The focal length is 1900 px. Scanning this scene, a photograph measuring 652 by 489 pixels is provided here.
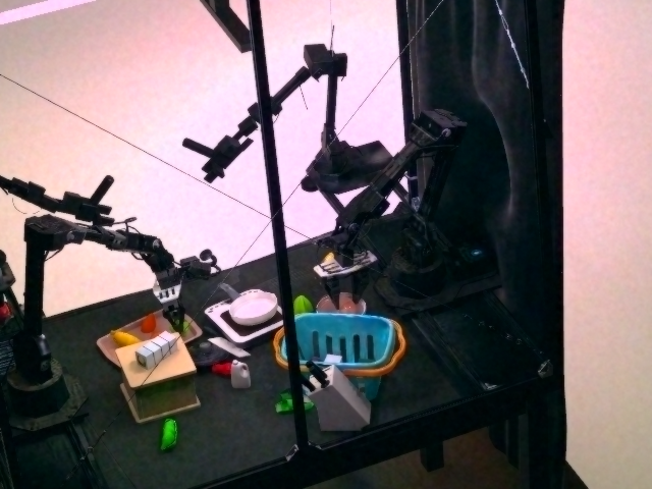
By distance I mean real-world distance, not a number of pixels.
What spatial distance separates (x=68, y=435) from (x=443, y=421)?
0.824m

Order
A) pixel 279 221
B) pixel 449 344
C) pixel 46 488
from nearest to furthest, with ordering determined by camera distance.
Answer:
pixel 279 221 < pixel 46 488 < pixel 449 344

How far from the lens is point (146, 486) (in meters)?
4.050

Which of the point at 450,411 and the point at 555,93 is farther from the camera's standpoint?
the point at 450,411

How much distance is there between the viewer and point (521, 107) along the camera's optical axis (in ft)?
13.085

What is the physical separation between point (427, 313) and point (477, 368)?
21.5 centimetres

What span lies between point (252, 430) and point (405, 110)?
0.935m

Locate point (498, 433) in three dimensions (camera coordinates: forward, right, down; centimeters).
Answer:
(476.5, 43.3, 47.4)

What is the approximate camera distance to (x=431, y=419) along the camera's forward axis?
4.151 meters

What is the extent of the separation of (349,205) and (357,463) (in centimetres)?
58.4

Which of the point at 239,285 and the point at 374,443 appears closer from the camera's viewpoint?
the point at 374,443

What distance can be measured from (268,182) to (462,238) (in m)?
1.088

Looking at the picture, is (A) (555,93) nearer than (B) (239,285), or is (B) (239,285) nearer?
(A) (555,93)

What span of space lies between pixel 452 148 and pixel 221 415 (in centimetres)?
80.5

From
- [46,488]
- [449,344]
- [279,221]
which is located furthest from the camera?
[449,344]

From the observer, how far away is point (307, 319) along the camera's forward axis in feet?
14.053

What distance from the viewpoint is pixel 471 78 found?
4.281 metres

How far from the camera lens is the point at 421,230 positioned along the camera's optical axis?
441.8 centimetres

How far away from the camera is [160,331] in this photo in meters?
4.429

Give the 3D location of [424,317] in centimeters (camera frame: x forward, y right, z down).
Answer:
(442.3, 22.9, 16.9)

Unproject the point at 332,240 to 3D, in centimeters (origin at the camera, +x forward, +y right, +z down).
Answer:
(431.5, 1.5, -0.8)

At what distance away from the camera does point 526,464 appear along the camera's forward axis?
437.8cm

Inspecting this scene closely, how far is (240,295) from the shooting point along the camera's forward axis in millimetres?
4482
